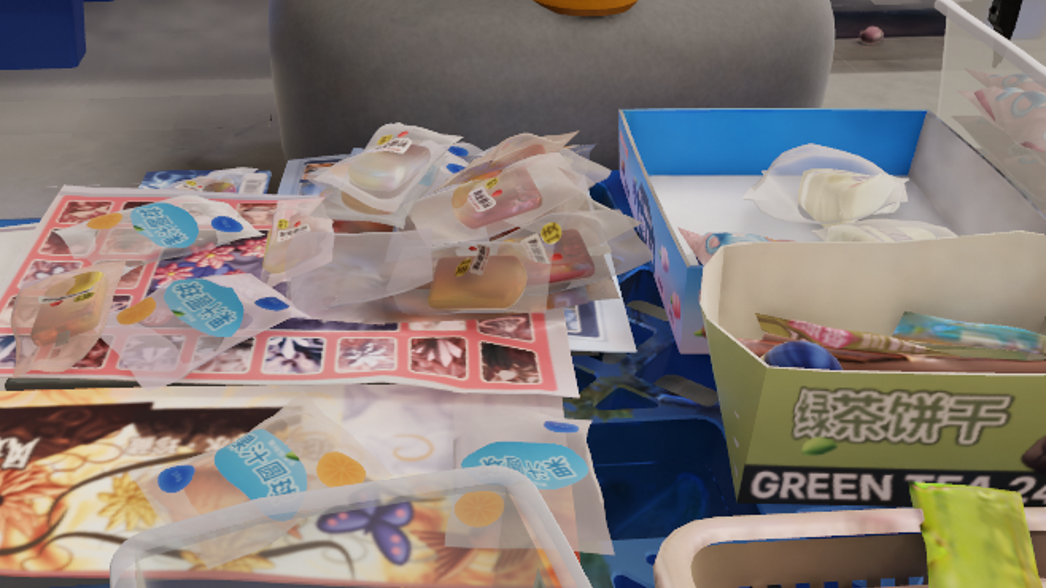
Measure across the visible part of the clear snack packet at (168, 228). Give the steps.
Physical size ≈ 11.4 cm
Endpoints: (73, 256), (234, 209)
Size in the image = √((234 − 73)² + (256 − 209)²) = 168 px
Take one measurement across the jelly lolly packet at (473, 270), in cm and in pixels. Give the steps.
Physical size ≈ 4.4 cm
Endpoints: (473, 241), (473, 313)
Size in the image = 313 − 241 = 72 px
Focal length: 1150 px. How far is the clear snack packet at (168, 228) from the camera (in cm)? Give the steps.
Depth = focal length × physical size ÷ size in the image = 1150 × 11.4 ÷ 168 = 78.0 cm
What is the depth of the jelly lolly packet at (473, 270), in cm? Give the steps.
Depth = focal length × physical size ÷ size in the image = 1150 × 4.4 ÷ 72 = 70.3 cm
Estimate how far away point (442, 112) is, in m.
0.986
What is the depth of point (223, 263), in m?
0.738
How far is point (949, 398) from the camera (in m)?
0.567
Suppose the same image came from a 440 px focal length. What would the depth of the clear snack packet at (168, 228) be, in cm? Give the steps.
Depth = focal length × physical size ÷ size in the image = 440 × 11.4 ÷ 168 = 29.9 cm
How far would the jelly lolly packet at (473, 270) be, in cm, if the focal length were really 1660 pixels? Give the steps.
Depth = focal length × physical size ÷ size in the image = 1660 × 4.4 ÷ 72 = 101.4 cm
